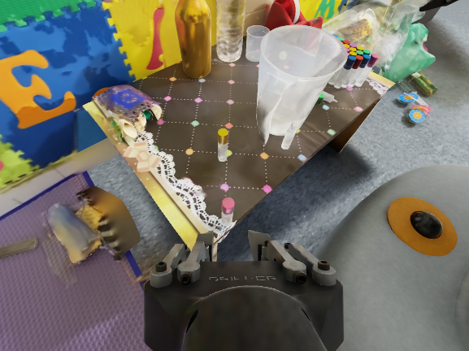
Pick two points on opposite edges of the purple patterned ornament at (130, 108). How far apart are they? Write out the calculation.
Physical span ≈ 10.2 cm
Edge pixels: (108, 122), (150, 97)
Apparent span = √((150 - 108)² + (122 - 97)²) = 49 px
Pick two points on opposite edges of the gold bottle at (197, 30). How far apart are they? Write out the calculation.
Physical span ≈ 7.3 cm
Edge pixels: (176, 30), (211, 30)
Apparent span = 211 - 176 = 35 px
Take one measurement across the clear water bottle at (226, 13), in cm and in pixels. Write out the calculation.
Physical span ≈ 6.5 cm
Edge pixels: (216, 13), (245, 13)
Apparent span = 245 - 216 = 29 px
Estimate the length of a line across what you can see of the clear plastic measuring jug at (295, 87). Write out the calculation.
Physical span ≈ 11.7 cm
Edge pixels: (259, 62), (316, 102)
Apparent span = √((316 - 259)² + (102 - 62)²) = 70 px
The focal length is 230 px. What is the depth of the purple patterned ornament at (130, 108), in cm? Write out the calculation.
Depth = focal length · physical span / apparent span = 230 · 10.2 / 49 = 47.9 cm
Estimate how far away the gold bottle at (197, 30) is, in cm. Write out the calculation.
Depth = focal length · physical span / apparent span = 230 · 7.3 / 35 = 48.0 cm
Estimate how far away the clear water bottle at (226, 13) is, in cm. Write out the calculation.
Depth = focal length · physical span / apparent span = 230 · 6.5 / 29 = 51.6 cm
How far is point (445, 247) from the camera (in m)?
0.335
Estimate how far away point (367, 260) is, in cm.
33.4
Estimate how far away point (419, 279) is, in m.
0.312
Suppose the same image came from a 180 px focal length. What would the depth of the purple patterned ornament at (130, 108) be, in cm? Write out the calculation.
Depth = focal length · physical span / apparent span = 180 · 10.2 / 49 = 37.5 cm
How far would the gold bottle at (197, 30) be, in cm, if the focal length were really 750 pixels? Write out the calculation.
Depth = focal length · physical span / apparent span = 750 · 7.3 / 35 = 156.4 cm
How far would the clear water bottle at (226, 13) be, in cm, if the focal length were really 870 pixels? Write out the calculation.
Depth = focal length · physical span / apparent span = 870 · 6.5 / 29 = 195.0 cm
